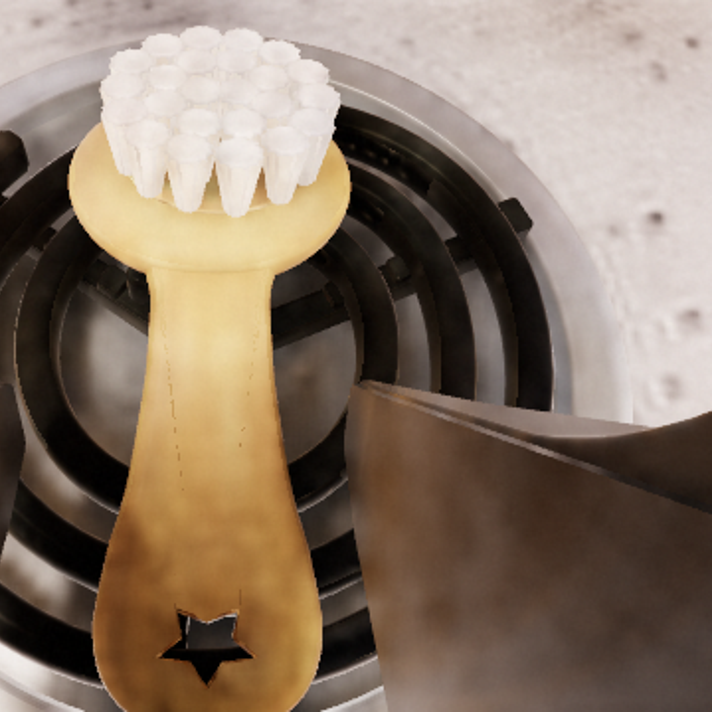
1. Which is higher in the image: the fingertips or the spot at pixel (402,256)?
The spot at pixel (402,256).
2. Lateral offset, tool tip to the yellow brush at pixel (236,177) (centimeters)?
Right: 0.7 centimeters.
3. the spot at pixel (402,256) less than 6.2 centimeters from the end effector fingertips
Yep.
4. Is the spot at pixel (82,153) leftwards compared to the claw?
Yep.
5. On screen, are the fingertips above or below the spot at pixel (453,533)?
Above.
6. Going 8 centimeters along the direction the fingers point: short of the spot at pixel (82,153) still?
Nope.
